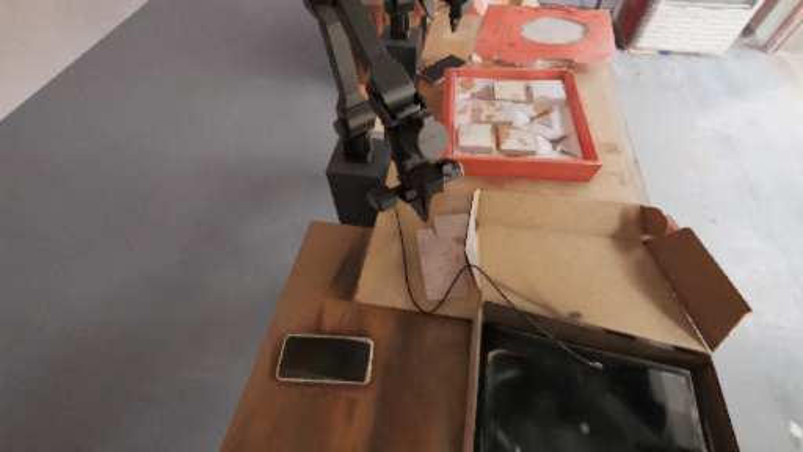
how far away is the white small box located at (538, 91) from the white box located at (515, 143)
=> 22.7 cm
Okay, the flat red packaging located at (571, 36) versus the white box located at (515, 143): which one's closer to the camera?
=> The white box
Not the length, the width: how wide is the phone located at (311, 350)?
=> 7.7 cm
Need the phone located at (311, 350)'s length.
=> 16.0 cm
